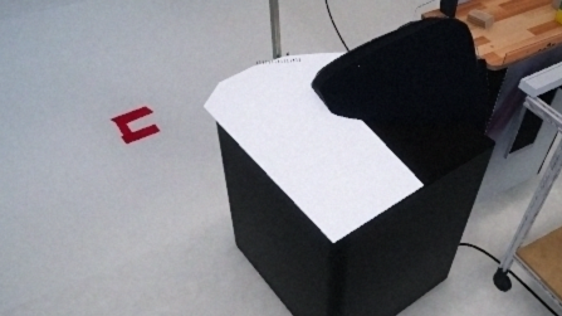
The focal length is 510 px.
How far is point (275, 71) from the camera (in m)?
1.16
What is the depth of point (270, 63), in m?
1.18
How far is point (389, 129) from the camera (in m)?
1.04
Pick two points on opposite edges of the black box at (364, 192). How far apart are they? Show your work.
Physical size ≈ 70.0 cm
Edges: (259, 61), (438, 284)
Apparent size = √((438 − 259)² + (284 − 61)²) = 286 px
